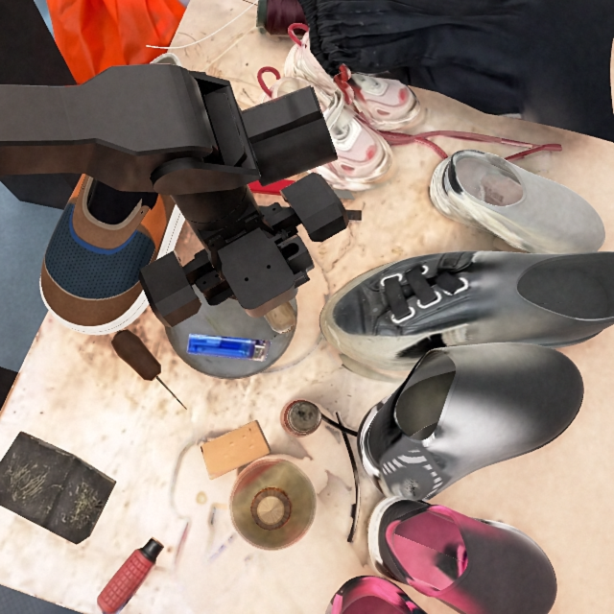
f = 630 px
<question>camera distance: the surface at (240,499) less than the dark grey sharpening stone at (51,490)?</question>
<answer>Yes.</answer>
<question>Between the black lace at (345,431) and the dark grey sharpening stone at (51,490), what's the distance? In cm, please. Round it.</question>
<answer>Roughly 29 centimeters.</answer>
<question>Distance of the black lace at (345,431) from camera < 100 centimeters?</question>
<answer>Yes.</answer>
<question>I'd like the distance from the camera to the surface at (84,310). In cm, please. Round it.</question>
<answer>Roughly 59 centimeters.</answer>
